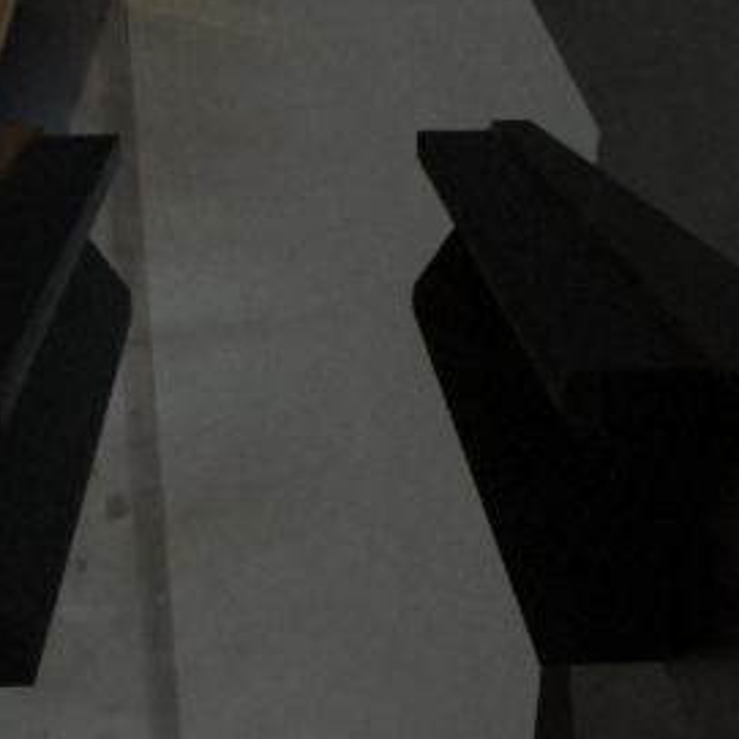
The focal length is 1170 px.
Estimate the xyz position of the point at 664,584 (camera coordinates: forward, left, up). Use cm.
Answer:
(6.9, -1.7, -1.3)

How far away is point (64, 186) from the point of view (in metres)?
0.097

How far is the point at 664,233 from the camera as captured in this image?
8.3 centimetres

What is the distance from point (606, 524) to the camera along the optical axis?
69 mm

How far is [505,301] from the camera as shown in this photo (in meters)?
0.077

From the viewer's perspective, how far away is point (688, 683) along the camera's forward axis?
0.219 ft

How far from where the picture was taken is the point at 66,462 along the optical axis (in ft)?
0.277

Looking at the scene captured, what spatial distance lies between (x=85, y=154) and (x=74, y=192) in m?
0.014

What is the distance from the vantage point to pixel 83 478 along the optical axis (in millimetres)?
87

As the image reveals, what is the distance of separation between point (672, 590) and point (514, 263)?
2.4 cm

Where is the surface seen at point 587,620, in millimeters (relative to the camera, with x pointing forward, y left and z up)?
(69, -13, -15)

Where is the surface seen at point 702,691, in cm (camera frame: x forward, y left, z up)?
(6.5, -1.8, -1.8)

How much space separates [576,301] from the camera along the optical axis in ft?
0.238

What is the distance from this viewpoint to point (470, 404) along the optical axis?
0.095m
